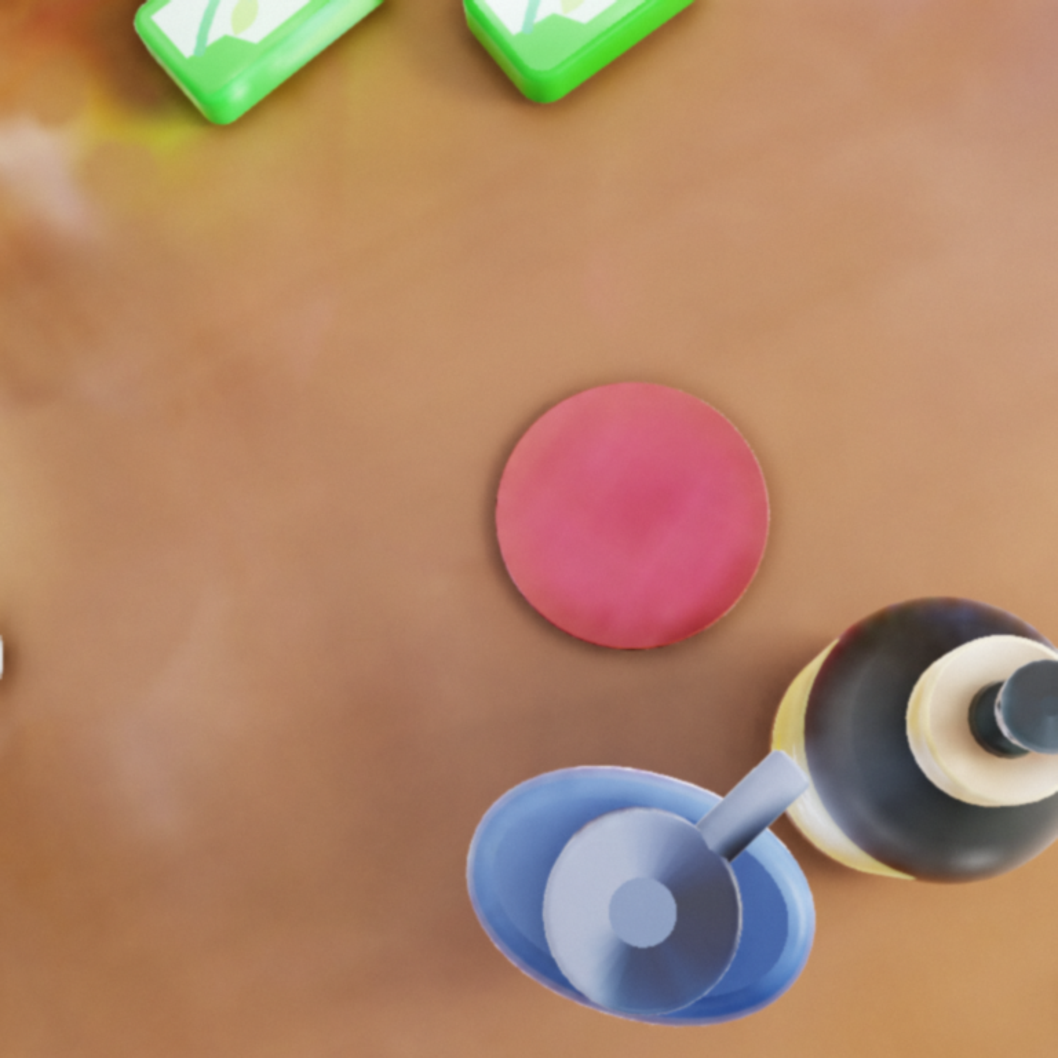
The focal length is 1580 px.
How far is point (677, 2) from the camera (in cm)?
56.0
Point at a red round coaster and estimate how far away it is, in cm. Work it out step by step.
Pixel: (597, 535)
Edges: (536, 420), (727, 611)
Apparent span = sqrt((727 - 536)^2 + (611 - 420)^2) = 270 px
Real span ≈ 9.2 cm
Depth = focal length * real span / apparent span = 1580 * 9.2 / 270 = 53.8 cm
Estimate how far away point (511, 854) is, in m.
0.35
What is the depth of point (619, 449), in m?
0.54
